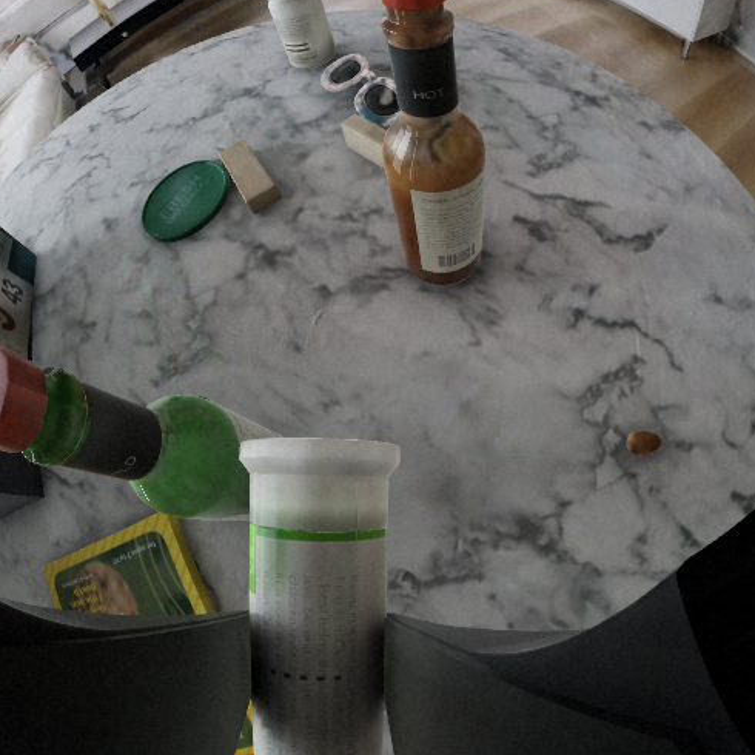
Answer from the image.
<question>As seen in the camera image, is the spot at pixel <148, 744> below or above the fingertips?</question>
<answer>Below</answer>
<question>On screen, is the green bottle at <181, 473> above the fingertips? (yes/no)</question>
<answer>Yes</answer>
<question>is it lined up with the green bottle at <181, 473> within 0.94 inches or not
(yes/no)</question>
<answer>No</answer>
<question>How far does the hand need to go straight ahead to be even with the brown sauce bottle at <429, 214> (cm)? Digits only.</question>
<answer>12.9</answer>
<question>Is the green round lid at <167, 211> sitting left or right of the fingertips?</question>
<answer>left</answer>
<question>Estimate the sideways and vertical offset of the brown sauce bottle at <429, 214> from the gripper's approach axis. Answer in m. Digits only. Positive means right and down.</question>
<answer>(0.046, -0.102)</answer>
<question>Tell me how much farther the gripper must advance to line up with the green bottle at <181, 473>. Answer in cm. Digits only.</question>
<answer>5.3</answer>
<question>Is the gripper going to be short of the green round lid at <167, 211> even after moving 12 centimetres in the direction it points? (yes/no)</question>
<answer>Yes</answer>
